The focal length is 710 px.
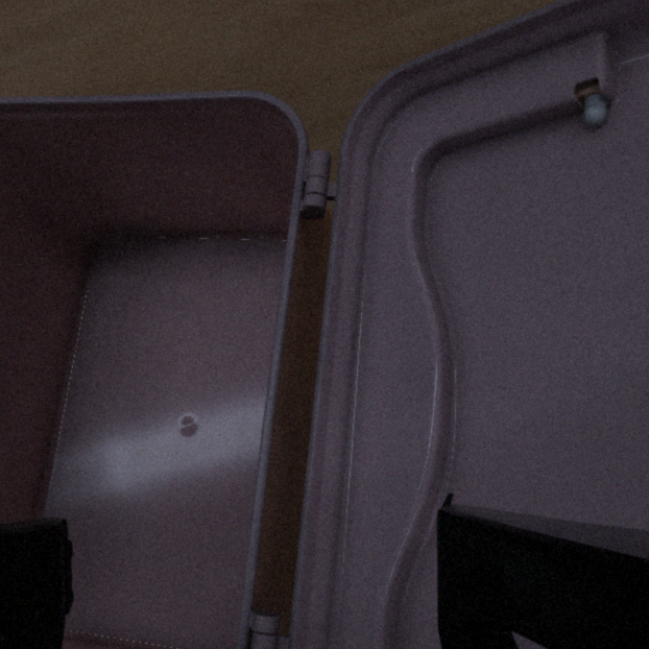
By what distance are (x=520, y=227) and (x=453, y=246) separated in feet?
0.075

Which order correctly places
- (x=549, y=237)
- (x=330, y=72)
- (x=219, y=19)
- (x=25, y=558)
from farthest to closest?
(x=219, y=19), (x=330, y=72), (x=549, y=237), (x=25, y=558)

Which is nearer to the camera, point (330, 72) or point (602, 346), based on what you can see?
point (602, 346)

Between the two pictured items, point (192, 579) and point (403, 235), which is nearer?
point (403, 235)

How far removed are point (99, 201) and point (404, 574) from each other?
0.786 feet

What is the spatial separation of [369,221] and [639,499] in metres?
0.117

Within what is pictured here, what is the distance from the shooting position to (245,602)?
20.4cm

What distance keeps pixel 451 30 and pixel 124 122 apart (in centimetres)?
20.3

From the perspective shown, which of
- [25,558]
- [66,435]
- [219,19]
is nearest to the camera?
[25,558]

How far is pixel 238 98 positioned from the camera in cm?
25.1

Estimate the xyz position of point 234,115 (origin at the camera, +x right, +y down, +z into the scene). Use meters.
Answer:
(-0.034, -0.078, 0.261)

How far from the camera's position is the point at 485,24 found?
0.381 m

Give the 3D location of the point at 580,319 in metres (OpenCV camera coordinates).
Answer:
(0.068, -0.001, 0.188)

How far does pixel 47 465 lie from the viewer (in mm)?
358

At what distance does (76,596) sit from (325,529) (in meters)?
0.187

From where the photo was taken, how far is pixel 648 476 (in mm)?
168

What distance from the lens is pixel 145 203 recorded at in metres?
0.347

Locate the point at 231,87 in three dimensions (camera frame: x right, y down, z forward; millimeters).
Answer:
(-54, -137, 403)

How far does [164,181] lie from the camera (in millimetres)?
319

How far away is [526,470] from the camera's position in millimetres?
188

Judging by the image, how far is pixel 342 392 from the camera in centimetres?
22.0

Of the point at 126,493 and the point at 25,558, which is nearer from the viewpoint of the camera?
the point at 25,558

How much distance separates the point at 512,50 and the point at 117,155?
0.172 m
